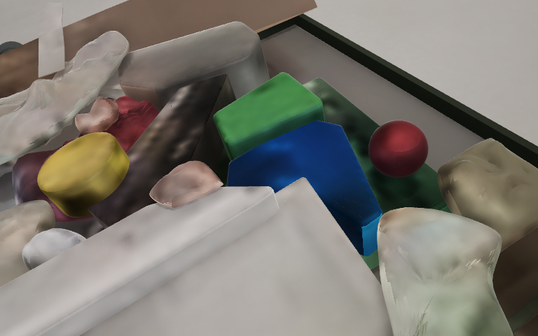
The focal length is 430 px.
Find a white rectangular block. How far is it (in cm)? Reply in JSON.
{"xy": [197, 225], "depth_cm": 15.7}
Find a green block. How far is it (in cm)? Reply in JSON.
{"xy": [260, 123], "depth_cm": 21.5}
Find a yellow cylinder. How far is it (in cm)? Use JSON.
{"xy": [75, 165], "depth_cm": 20.7}
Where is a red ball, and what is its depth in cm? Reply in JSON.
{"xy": [401, 149], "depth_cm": 19.2}
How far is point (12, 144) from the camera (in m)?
0.228
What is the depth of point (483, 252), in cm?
12.9
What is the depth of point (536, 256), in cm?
19.1
